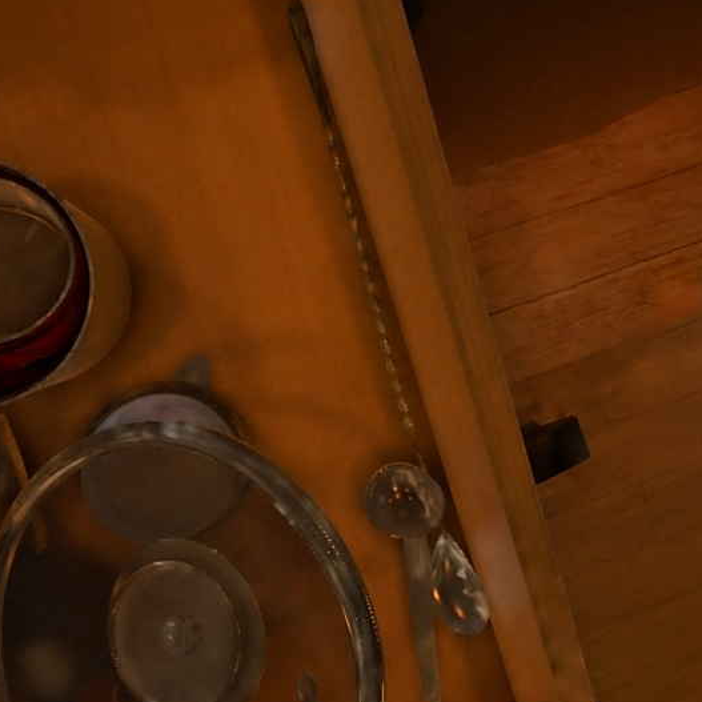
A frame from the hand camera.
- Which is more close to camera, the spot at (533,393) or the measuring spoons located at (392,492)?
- the measuring spoons located at (392,492)
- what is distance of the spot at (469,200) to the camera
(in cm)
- roughly 84 cm
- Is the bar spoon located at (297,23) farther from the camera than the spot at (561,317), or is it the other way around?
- the spot at (561,317)
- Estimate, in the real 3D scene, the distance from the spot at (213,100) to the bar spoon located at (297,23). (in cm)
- roughly 5 cm
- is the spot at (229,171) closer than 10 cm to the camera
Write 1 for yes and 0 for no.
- 0
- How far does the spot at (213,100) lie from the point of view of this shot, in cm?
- roughly 22 cm
